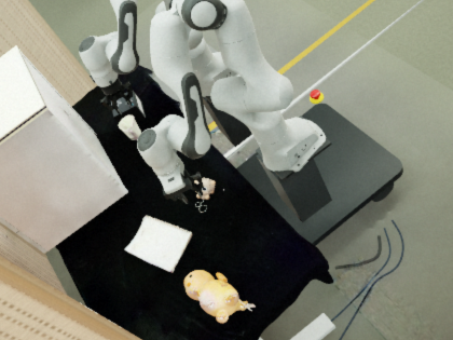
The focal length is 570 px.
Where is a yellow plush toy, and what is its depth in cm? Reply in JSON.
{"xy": [213, 297], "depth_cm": 165.9}
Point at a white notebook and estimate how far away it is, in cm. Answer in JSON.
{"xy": [164, 238], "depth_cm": 196.8}
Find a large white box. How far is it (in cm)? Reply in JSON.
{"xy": [71, 177], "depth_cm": 193.8}
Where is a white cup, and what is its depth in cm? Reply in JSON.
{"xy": [128, 121], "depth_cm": 231.1}
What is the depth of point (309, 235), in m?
2.371
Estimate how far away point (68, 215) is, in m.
2.041
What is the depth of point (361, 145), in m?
2.500
